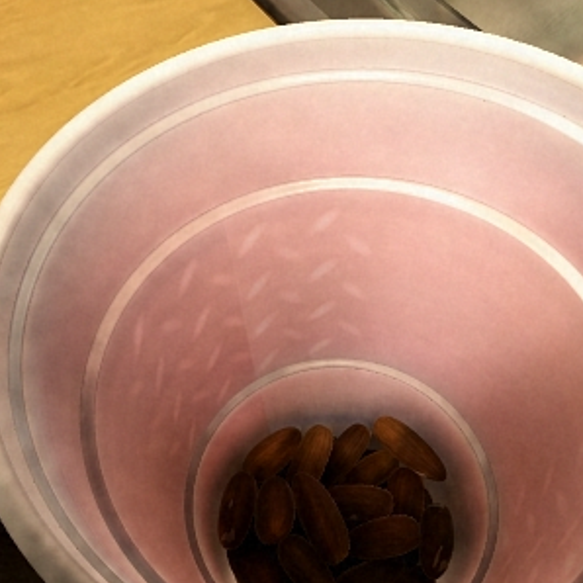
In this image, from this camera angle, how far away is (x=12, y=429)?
0.067 metres

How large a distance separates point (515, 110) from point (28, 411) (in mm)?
83

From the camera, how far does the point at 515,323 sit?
12.1 cm

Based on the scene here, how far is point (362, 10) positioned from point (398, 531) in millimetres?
280

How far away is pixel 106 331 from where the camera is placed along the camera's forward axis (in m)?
0.101

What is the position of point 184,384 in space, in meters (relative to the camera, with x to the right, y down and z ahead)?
(-0.023, 0.021, 0.132)

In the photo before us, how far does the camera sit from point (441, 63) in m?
0.103

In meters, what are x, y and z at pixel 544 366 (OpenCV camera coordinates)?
(0.048, 0.015, 0.117)

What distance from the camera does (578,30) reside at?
1.806 ft

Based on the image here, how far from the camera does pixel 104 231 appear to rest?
98 mm

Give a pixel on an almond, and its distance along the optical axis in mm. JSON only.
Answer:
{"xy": [319, 519], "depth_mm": 144}

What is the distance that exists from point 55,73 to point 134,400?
238 mm

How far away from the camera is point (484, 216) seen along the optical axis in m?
0.115

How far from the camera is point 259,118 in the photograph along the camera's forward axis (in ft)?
0.354
